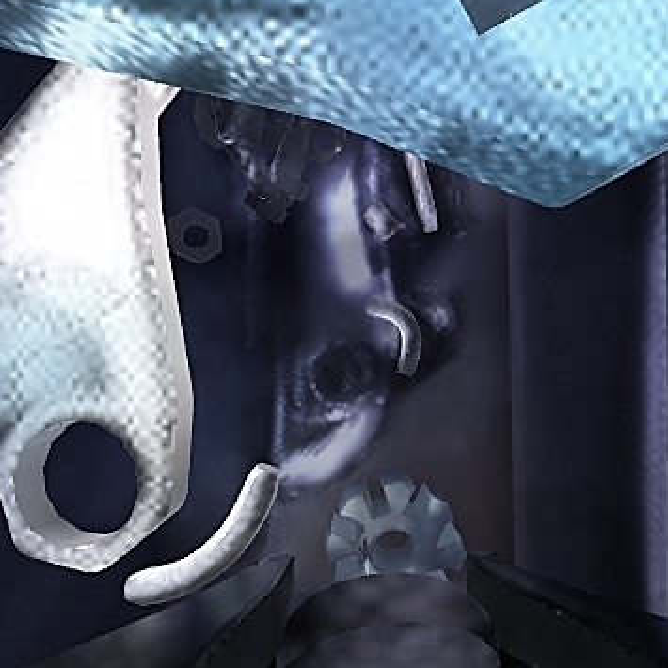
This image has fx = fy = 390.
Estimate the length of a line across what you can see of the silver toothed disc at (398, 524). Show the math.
Physical size ≈ 3.2 cm
Opposite edges: (327, 526), (451, 524)
Size in pixels = √((451 - 327)² + (526 - 524)²) = 124 px
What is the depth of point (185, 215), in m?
0.091
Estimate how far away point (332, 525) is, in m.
0.092
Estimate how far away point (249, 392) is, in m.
0.100
